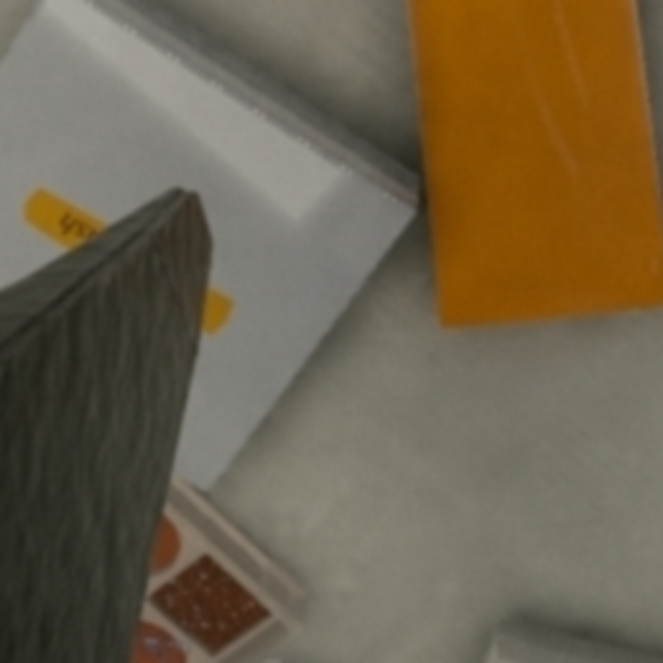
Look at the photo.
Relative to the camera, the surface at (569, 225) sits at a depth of 226 millimeters.
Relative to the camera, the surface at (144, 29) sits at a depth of 218 millimeters.
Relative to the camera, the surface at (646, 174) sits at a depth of 223 millimeters.
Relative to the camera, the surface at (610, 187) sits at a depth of 221 millimeters.
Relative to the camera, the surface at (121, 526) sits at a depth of 128 millimeters.
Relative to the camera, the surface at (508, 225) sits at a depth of 227 millimeters.
